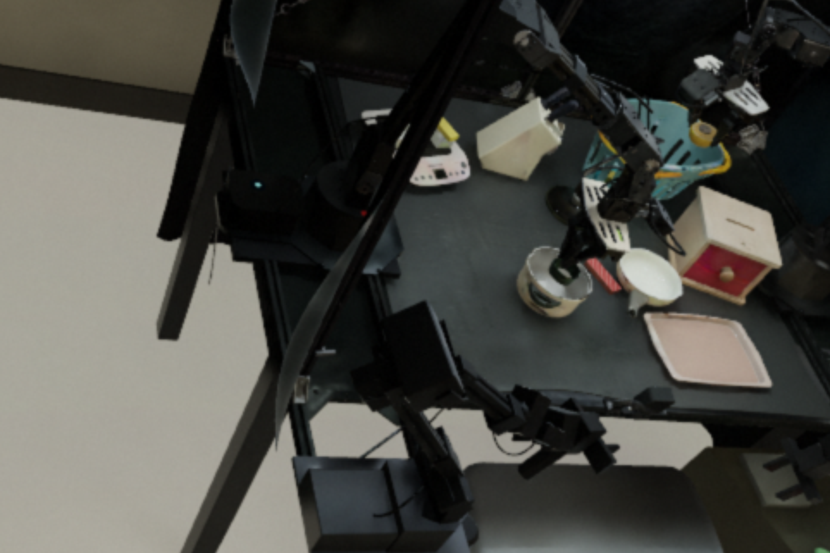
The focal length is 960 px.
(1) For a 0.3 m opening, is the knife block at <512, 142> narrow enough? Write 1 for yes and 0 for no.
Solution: 1
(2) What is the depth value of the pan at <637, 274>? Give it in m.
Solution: 1.72
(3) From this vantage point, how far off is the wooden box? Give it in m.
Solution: 1.70
